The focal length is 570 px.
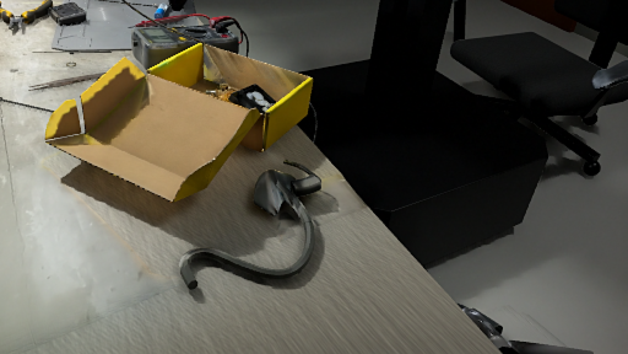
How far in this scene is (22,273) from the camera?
1.658 feet

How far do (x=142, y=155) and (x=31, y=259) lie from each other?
165 millimetres

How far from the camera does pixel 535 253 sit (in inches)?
56.21

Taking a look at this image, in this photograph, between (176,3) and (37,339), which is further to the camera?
(176,3)

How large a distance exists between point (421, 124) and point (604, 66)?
2.970 feet

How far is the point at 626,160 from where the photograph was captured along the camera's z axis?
6.043 feet

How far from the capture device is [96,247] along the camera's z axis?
540 millimetres

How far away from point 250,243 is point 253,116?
15.0 centimetres

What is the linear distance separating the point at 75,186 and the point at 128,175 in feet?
0.230

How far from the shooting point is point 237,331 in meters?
0.477

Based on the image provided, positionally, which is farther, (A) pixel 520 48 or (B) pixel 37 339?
(A) pixel 520 48

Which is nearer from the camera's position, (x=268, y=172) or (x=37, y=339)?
(x=37, y=339)

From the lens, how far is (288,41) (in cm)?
235.9

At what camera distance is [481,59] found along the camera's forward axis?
176.8cm

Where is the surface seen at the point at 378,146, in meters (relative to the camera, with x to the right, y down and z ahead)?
(0.149, -0.069, 1.310)

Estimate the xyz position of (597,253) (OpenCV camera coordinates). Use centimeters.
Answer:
(72.6, 19.6, 145.1)

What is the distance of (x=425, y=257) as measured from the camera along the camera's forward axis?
1295 mm
